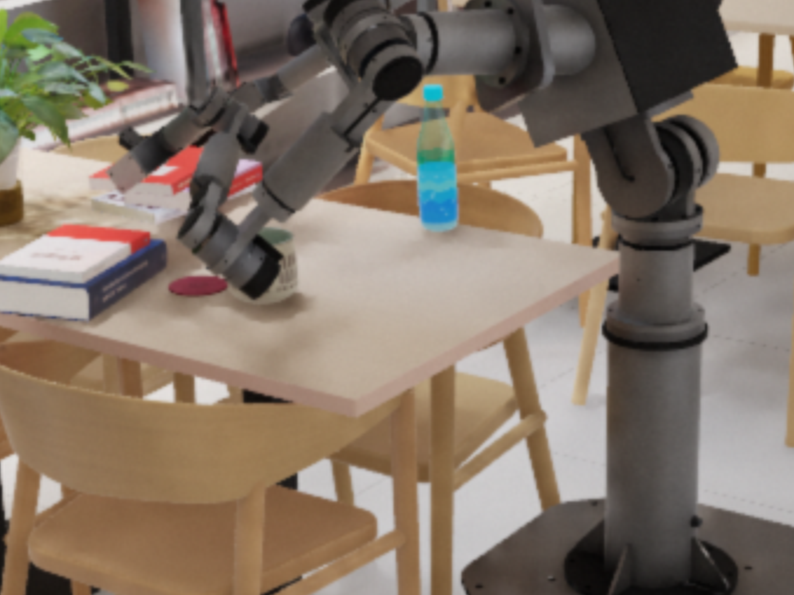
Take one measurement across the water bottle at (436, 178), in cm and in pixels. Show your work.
Actual size ≈ 20.5 cm
Endpoints: (436, 101), (436, 231)
Size in pixels = 231 − 101 = 130 px
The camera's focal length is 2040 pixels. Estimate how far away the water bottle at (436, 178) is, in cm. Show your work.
Distance from the camera = focal length × actual size / size in pixels = 2040 × 20.5 / 130 = 321.7 cm
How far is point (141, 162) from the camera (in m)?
2.93
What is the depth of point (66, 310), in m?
2.93
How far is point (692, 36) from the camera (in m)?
2.77
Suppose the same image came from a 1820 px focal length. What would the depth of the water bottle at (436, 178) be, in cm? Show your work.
Distance from the camera = focal length × actual size / size in pixels = 1820 × 20.5 / 130 = 287.0 cm
